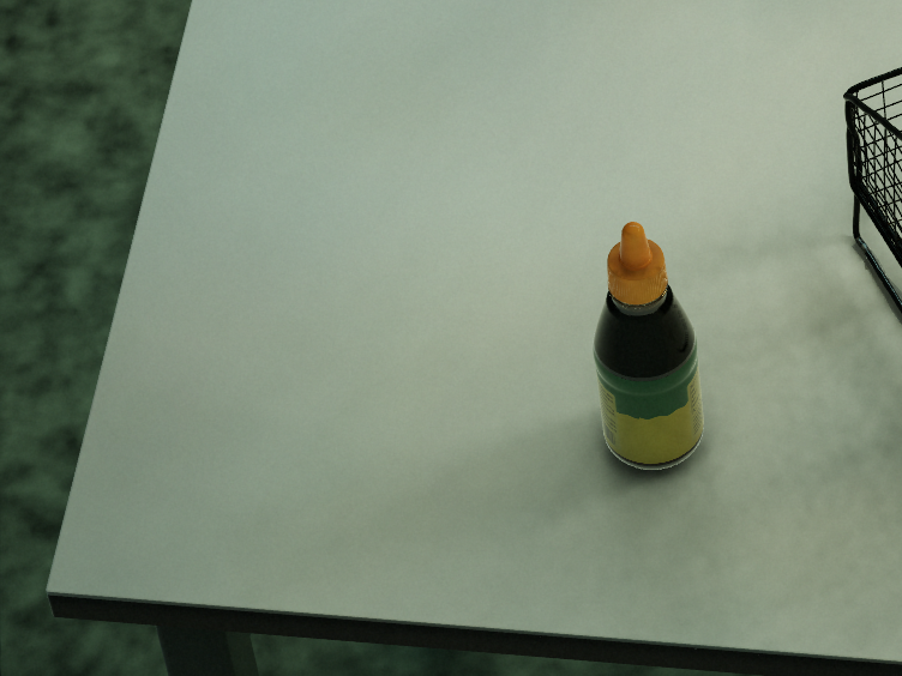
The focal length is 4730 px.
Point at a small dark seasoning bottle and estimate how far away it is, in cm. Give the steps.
Location: (663, 422)
Opposite edges: (597, 383), (699, 372)
Size in pixels = √((699 - 597)² + (383 - 372)²) = 103 px
Actual size ≈ 5.5 cm
Depth = focal length · actual size / size in pixels = 4730 · 5.5 / 103 = 252.6 cm
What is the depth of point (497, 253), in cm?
268.1
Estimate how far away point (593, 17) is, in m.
2.79
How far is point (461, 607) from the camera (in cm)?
253.1
